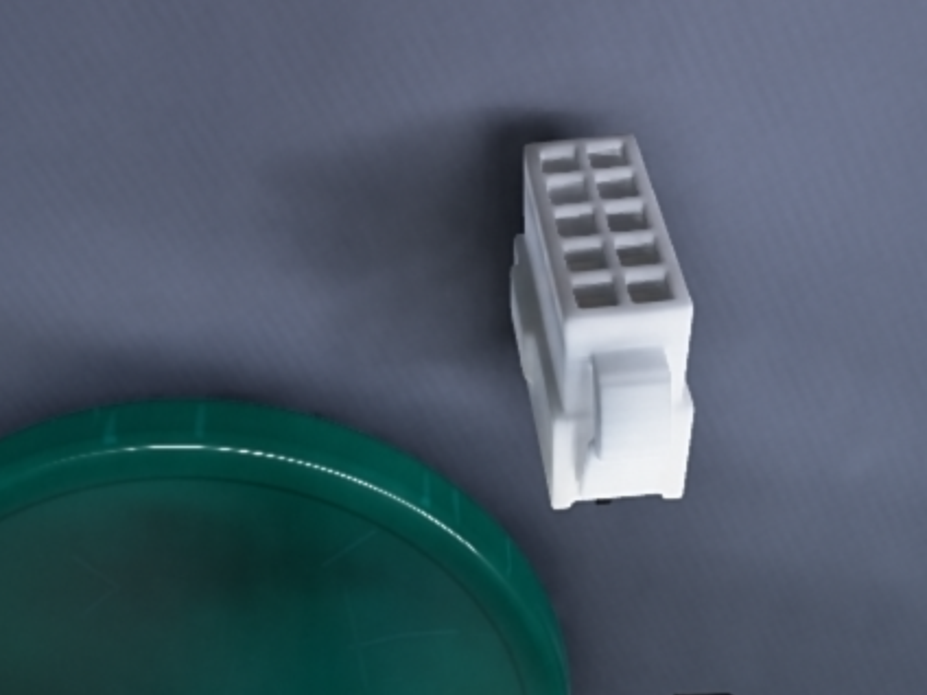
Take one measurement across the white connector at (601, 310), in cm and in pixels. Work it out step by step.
True span: about 3.2 cm
Edges: (586, 137), (619, 495)
Span in the image = sqrt((619 - 586)^2 + (495 - 137)^2) = 360 px
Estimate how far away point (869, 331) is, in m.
0.131
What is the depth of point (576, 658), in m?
0.151
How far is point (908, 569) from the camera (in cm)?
14.4
